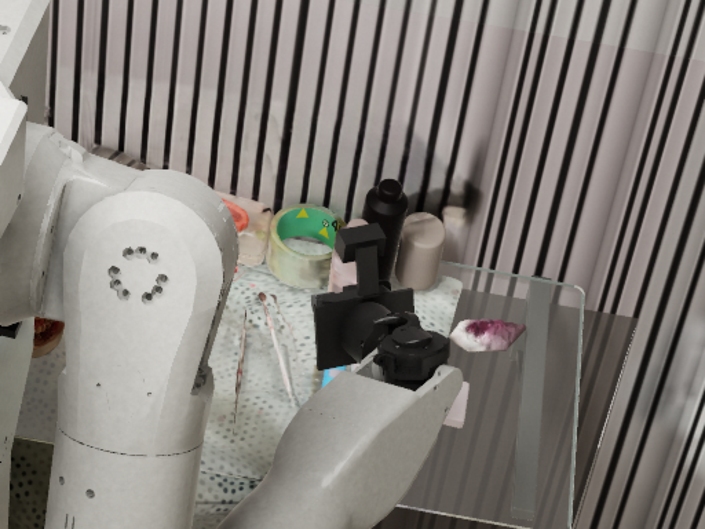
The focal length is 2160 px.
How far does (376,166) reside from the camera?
7.930 feet

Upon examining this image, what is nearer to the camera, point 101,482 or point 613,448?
point 101,482

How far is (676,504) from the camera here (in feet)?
8.98

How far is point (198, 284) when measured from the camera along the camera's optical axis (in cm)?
157.9

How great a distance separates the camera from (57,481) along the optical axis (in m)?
1.65

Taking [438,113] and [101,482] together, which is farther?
[438,113]

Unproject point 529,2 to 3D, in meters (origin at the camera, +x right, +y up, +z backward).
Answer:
(0.184, 0.272, -2.244)

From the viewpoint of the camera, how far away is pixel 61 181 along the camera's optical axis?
5.204 ft

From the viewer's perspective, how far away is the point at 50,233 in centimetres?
157.9

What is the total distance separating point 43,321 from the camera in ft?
7.46

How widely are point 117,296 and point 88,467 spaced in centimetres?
13.7

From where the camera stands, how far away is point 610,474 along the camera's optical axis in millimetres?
2714

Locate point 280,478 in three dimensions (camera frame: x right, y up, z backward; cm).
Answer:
(-6.3, -18.6, -187.8)

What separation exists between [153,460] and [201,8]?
79.5cm

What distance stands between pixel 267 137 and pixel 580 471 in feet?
2.12

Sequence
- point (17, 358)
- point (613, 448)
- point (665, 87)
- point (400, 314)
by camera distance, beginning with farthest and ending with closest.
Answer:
point (613, 448), point (665, 87), point (400, 314), point (17, 358)

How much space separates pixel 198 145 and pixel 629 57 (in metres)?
0.49
